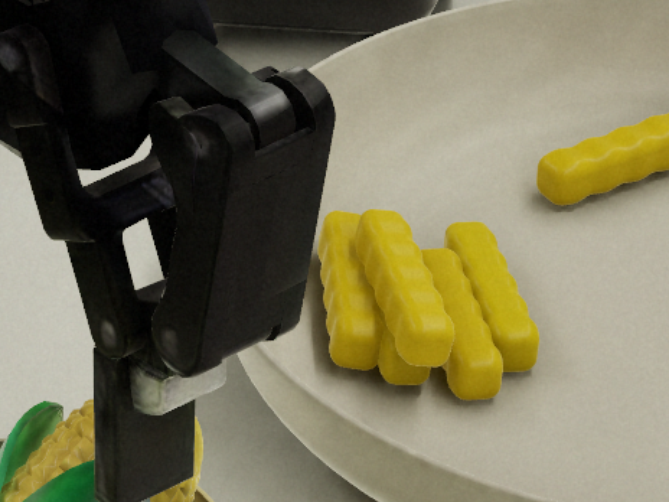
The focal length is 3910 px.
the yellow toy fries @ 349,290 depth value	36.8 inches
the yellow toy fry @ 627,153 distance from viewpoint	39.4 inches
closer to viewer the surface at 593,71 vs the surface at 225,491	The surface at 225,491
